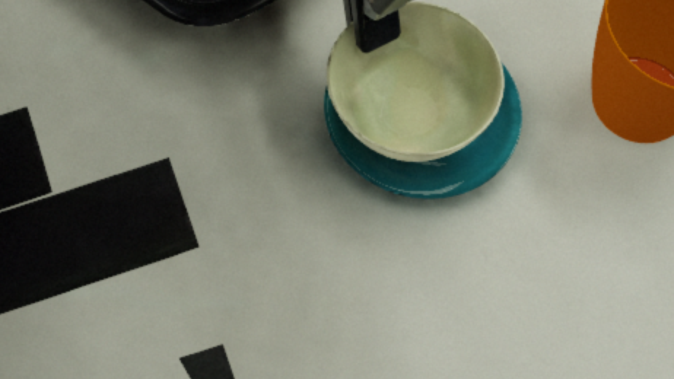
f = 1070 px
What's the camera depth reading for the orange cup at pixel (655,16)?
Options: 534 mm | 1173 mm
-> 534 mm
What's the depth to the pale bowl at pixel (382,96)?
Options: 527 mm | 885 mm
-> 527 mm
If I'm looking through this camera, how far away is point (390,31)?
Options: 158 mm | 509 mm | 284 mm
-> 509 mm
